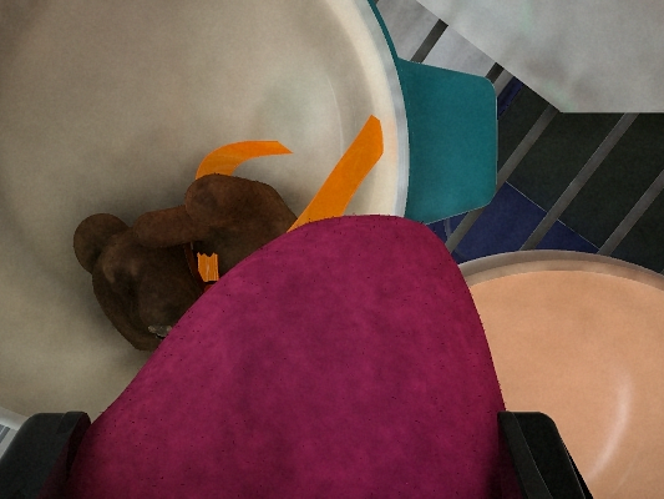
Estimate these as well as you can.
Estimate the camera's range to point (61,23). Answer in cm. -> Point (61,23) sits about 18.7 centimetres away.
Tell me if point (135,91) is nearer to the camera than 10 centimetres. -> nope
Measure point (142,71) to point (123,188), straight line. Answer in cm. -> About 3.3 centimetres, straight-line.
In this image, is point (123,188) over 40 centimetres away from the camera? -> nope
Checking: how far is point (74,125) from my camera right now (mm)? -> I'd estimate 192 millimetres.
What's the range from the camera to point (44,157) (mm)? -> Around 195 millimetres.
